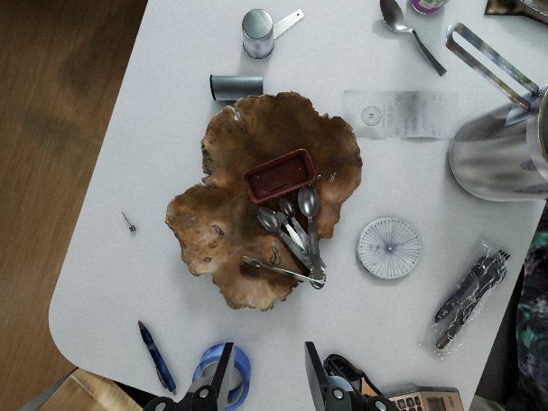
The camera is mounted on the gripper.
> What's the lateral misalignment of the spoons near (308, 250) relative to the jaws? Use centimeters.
Best guess: 5.8 centimeters to the right.
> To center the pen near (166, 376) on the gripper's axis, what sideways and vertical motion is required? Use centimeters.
It's 17.5 centimeters to the left and 15.9 centimeters down in the gripper's frame.
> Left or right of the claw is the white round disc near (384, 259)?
Right, no doubt.
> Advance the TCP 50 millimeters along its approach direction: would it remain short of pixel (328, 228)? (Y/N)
Y
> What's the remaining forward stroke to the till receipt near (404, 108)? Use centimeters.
Close to 13.0 centimeters.
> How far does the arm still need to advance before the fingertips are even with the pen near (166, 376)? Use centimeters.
16.8 centimeters ahead.
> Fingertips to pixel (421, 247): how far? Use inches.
roughly 12.2 inches
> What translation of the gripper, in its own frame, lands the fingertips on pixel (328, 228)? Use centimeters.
In the end effector's own frame, reaching pixel (328, 228) takes a move of 8.7 centimeters to the right, 9.4 centimeters up and 10.7 centimeters forward.
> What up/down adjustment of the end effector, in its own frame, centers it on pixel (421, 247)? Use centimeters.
The up/down offset of pixel (421, 247) from the tool axis, in gripper coordinates, is 5.9 centimeters up.
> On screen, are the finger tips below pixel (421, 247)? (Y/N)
Y.
